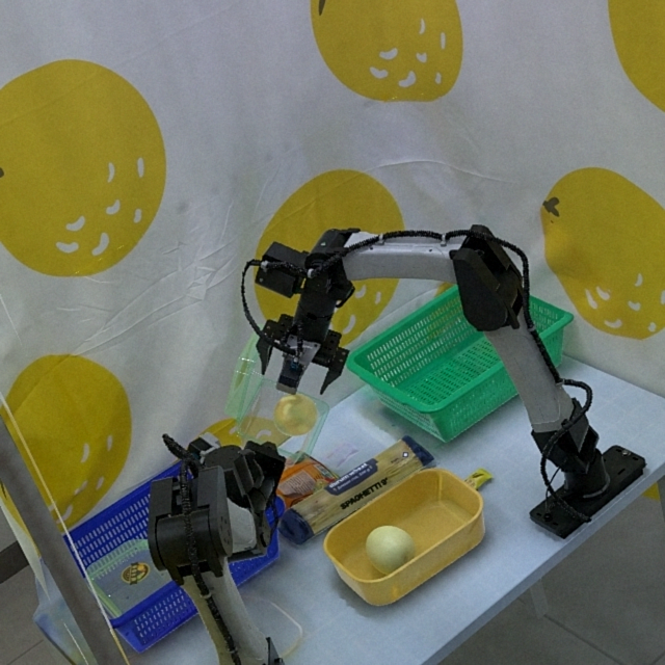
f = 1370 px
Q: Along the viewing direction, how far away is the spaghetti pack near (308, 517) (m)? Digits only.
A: 2.22
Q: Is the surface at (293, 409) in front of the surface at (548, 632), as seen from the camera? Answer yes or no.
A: yes
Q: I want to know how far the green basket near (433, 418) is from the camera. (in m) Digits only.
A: 2.29
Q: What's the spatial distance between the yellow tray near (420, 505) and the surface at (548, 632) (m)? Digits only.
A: 0.86
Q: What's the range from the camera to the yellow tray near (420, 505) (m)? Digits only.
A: 2.21
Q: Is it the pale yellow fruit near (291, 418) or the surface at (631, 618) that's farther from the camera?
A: surface at (631, 618)
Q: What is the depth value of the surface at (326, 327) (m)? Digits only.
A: 2.11
